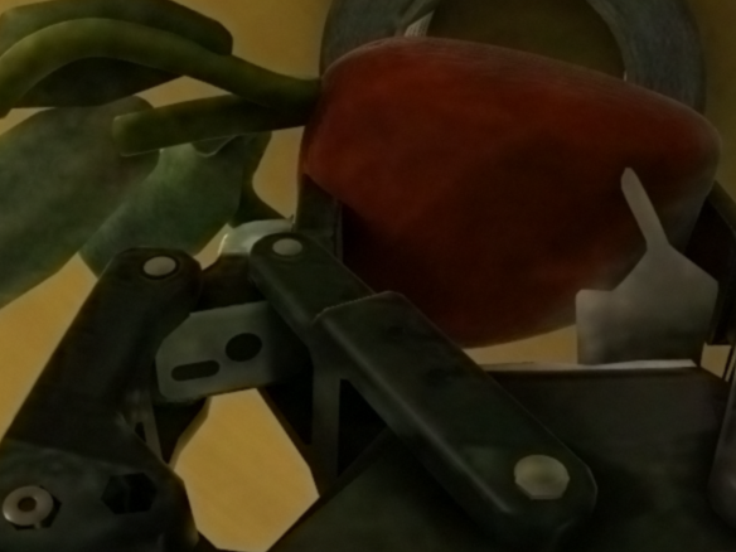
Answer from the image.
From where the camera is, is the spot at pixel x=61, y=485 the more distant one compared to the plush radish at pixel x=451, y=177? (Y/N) N
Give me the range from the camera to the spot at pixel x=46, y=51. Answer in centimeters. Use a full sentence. Measured from the camera, the spot at pixel x=46, y=51 is 13.0 cm away.
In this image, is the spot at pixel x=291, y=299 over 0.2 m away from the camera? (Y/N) N
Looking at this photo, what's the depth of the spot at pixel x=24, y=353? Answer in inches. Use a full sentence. From the viewpoint of this photo, the spot at pixel x=24, y=353 is 17.0 in away.
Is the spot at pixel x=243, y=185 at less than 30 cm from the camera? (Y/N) Y
